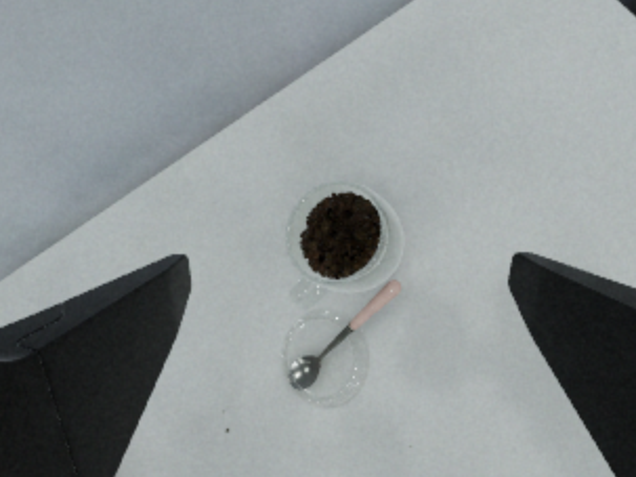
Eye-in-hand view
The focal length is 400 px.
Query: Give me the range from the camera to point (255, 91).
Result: Approximately 501 mm.
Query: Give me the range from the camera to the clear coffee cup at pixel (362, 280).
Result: Approximately 323 mm.
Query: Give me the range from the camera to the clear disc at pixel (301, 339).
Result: Approximately 411 mm.
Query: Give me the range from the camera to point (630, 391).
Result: Approximately 73 mm.
